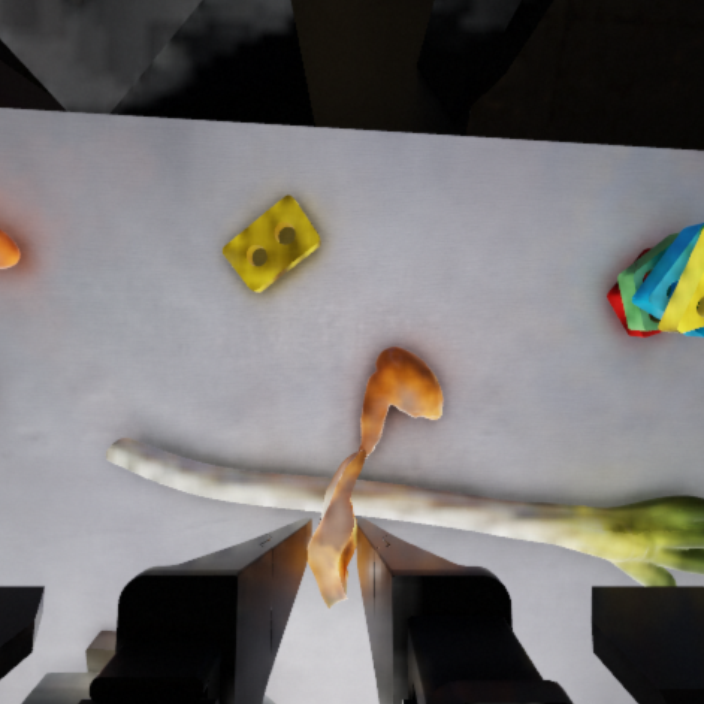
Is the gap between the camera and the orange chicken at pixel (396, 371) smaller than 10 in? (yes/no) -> Yes
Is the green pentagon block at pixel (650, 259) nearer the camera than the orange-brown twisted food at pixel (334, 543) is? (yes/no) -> No
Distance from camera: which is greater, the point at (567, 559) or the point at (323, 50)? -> point at (323, 50)
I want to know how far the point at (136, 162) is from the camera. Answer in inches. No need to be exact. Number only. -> 5
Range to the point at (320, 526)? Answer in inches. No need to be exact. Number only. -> 4
